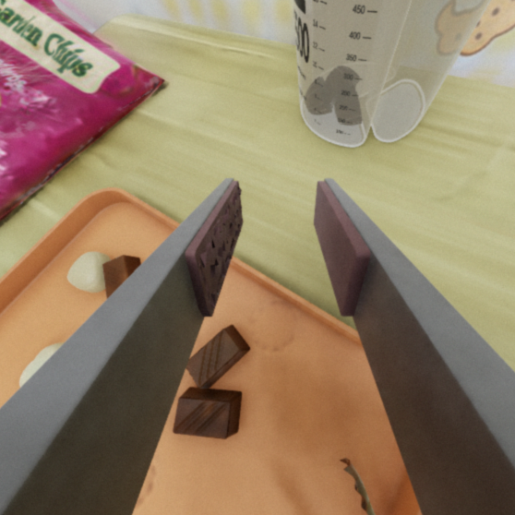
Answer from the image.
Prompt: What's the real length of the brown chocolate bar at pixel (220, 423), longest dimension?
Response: 37 millimetres

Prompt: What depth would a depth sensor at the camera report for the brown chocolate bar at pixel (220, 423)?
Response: 121 millimetres

